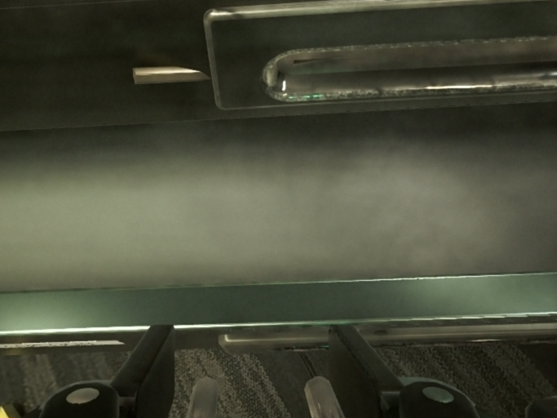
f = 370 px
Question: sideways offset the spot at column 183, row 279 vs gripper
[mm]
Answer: 38 millimetres to the left, roughly.

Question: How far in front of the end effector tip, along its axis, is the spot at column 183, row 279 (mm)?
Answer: Approximately 113 millimetres.

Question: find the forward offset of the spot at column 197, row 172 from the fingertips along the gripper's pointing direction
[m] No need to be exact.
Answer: Approx. 0.15 metres.

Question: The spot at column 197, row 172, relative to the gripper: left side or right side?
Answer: Pretty sure it's left.

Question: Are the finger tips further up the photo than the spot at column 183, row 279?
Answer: No.

